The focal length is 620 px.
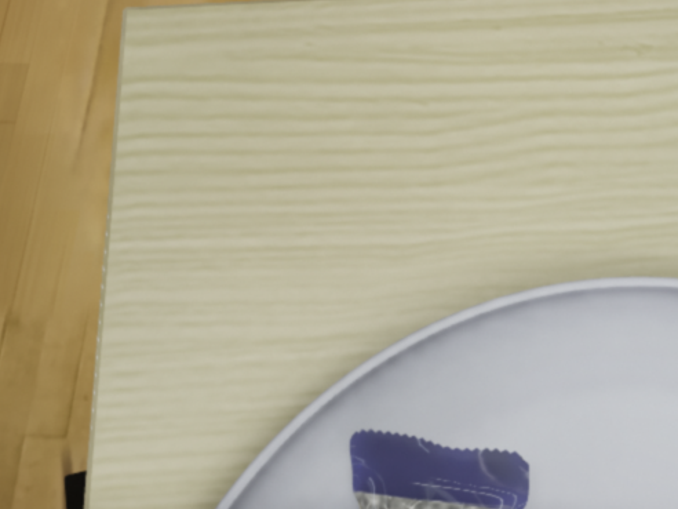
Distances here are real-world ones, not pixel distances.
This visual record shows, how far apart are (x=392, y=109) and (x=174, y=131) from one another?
7.1 centimetres

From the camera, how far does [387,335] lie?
0.18 m

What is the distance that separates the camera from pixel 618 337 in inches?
6.52

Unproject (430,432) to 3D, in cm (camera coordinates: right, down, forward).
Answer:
(2.6, 4.9, 16.8)

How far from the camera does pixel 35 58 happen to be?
1.12 meters

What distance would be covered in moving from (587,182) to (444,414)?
0.09 m

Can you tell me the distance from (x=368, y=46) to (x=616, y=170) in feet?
0.31

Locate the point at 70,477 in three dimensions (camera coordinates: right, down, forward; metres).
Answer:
(-0.315, 0.273, 0.810)

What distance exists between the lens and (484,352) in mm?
169

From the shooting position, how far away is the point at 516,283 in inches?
7.16

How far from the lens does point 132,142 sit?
0.21 m

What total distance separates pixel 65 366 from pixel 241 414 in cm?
85.5

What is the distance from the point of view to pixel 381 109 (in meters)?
0.21

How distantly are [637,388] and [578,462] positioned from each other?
27mm

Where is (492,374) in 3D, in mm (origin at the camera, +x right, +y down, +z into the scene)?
(44, 34, 169)

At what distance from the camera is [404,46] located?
0.696 ft

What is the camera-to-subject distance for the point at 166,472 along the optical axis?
0.18 m
